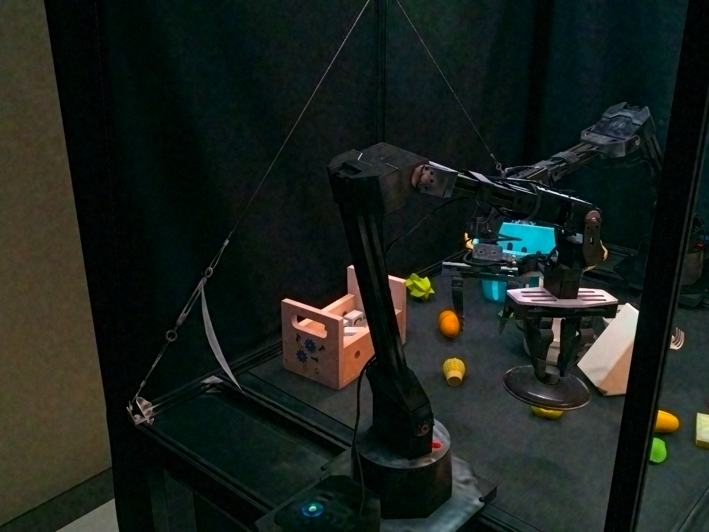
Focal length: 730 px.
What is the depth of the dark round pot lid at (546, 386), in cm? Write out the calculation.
True size ~ 12.3 cm
Edge pixels: (503, 376), (591, 398)
Apparent size = sqrt((591 - 503)**2 + (398 - 376)**2) = 91 px
Depth = focal length * true size / apparent size = 730 * 12.3 / 91 = 98.7 cm
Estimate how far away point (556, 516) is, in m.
0.95
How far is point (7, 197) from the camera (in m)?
1.68
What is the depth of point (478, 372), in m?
1.28
